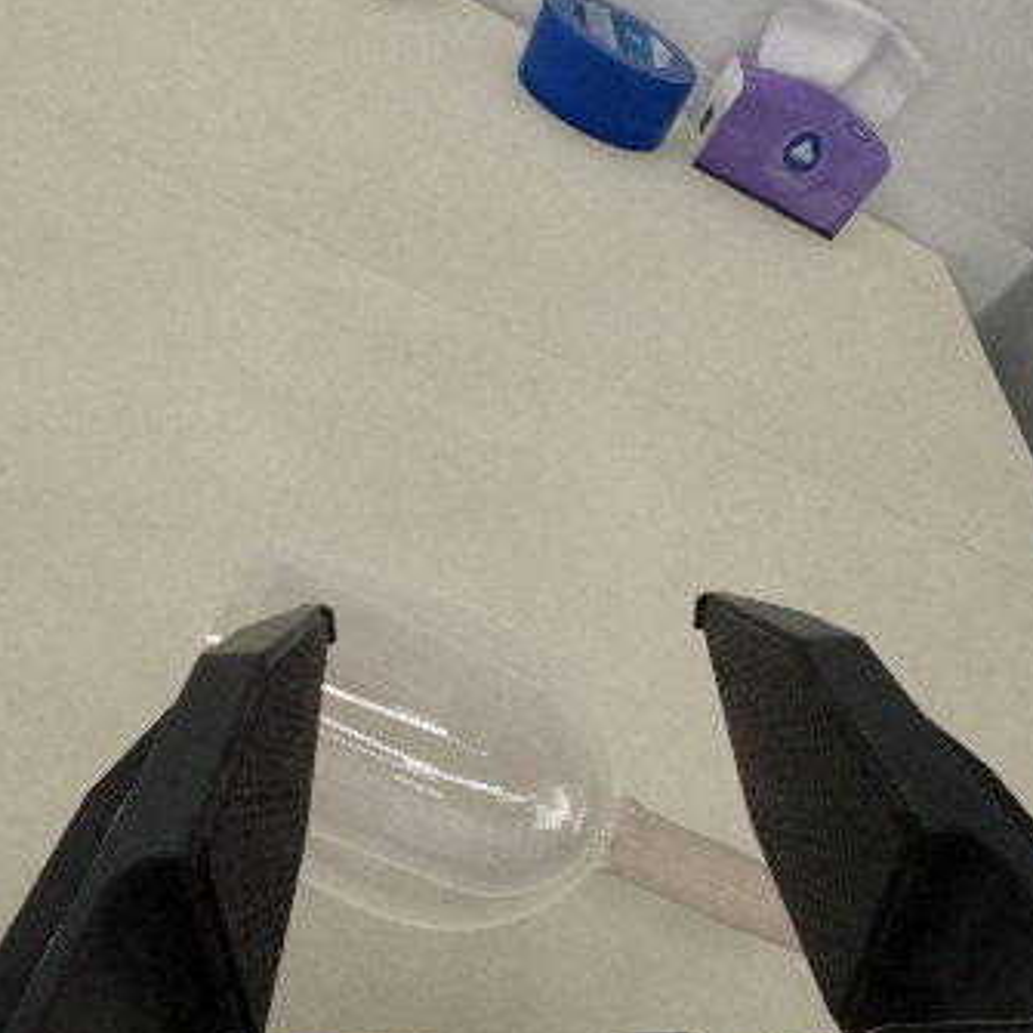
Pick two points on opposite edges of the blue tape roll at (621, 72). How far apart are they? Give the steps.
True span: about 11.4 cm
Edges: (529, 34), (680, 109)
Span in pixels = sqrt((680 - 529)^2 + (109 - 34)^2) = 169 px
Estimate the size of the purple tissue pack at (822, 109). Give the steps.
True span: about 13.2 cm
Edges: (727, 59), (884, 143)
Span in pixels = sqrt((884 - 727)^2 + (143 - 59)^2) = 178 px
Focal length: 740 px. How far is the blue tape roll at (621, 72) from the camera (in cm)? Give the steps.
Distance = focal length * true span / span in pixels = 740 * 11.4 / 169 = 49.9 cm
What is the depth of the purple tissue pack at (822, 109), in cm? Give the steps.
Distance = focal length * true span / span in pixels = 740 * 13.2 / 178 = 54.9 cm
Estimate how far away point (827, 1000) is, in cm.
7.0
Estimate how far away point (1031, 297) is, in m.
0.64
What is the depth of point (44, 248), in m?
0.26
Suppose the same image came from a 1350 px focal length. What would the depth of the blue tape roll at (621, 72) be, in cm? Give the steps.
Distance = focal length * true span / span in pixels = 1350 * 11.4 / 169 = 91.1 cm
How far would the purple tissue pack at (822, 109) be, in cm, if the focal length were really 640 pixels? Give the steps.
Distance = focal length * true span / span in pixels = 640 * 13.2 / 178 = 47.5 cm
